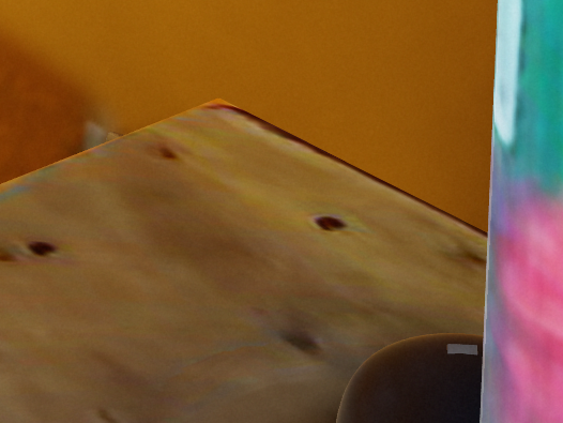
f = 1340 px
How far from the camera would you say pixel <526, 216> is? Around 145mm.
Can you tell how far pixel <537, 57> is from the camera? About 136mm.
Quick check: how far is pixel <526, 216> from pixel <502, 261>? Roughly 10mm.
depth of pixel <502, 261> Maybe 153mm.
